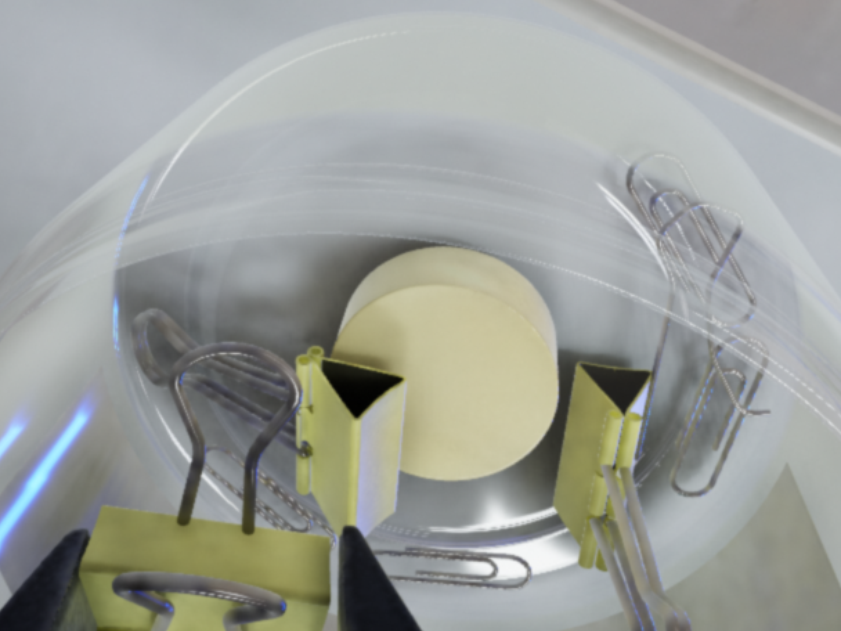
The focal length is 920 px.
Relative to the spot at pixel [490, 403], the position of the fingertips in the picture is lower.
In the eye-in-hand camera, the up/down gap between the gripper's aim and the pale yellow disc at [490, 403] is 0.3 cm up.
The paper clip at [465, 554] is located 6.4 cm from the end effector's fingertips.
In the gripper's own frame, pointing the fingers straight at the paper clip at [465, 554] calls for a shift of 3.9 cm right and 3.6 cm down.
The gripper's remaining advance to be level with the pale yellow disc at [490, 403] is 2.7 cm.
